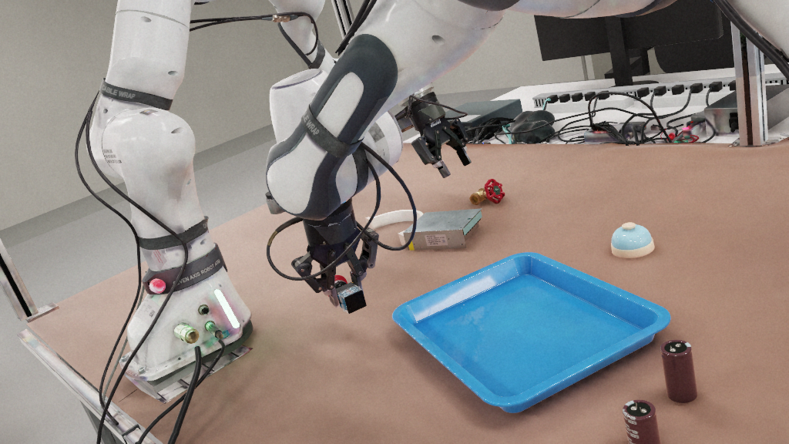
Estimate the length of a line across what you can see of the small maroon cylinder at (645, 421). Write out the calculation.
Actual size ~ 3.0 cm
Edges: (624, 425), (657, 420)
Size in the image = sqrt((657 - 624)**2 + (425 - 420)**2) = 33 px
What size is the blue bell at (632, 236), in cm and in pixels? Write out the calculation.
Actual size ~ 5.6 cm
Edges: (632, 222), (632, 258)
Size in the image = 258 - 222 = 36 px
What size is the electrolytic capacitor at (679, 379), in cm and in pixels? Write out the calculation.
Actual size ~ 6.6 cm
Edges: (674, 339), (683, 403)
Size in the image = sqrt((683 - 674)**2 + (403 - 339)**2) = 65 px
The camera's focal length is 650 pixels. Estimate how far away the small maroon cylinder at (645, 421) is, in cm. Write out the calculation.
Distance from the camera = focal length * actual size / size in the image = 650 * 3.0 / 33 = 59.1 cm
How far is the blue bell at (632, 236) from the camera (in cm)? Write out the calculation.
Distance from the camera = focal length * actual size / size in the image = 650 * 5.6 / 36 = 101.1 cm
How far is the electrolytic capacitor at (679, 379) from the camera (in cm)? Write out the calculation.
Distance from the camera = focal length * actual size / size in the image = 650 * 6.6 / 65 = 66.0 cm
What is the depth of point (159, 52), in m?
0.99
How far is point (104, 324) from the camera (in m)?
1.36
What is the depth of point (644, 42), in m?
2.00
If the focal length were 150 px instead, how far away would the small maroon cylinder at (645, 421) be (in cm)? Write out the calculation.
Distance from the camera = focal length * actual size / size in the image = 150 * 3.0 / 33 = 13.6 cm
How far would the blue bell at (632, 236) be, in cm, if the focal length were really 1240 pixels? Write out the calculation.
Distance from the camera = focal length * actual size / size in the image = 1240 * 5.6 / 36 = 192.9 cm
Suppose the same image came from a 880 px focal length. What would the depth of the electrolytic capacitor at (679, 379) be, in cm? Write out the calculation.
Distance from the camera = focal length * actual size / size in the image = 880 * 6.6 / 65 = 89.4 cm
